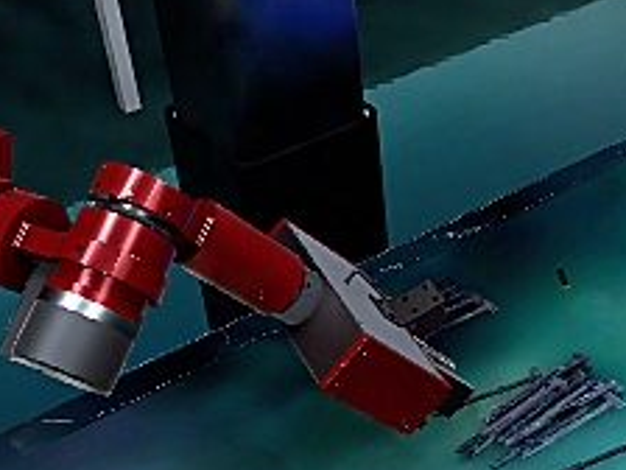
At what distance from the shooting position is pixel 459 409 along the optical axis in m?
0.876

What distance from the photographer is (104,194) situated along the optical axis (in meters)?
0.677

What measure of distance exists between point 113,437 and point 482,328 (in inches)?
11.67

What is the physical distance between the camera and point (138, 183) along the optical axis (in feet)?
2.209

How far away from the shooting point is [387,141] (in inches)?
109.33

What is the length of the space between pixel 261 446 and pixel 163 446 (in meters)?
0.072

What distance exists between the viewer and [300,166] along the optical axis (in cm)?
117.8

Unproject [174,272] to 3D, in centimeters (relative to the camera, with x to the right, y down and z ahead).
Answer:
(-26.9, 7.7, 242.0)

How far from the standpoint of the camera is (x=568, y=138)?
2.709m

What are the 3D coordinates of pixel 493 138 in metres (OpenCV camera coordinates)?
(0.413, -0.221, 2.742)

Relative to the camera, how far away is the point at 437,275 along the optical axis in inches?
40.18

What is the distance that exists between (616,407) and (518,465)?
0.094 meters

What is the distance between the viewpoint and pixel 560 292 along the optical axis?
98.2 centimetres

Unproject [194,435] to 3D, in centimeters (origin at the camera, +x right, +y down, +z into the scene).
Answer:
(-8.6, 14.7, 88.7)

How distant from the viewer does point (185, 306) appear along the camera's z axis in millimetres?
2322
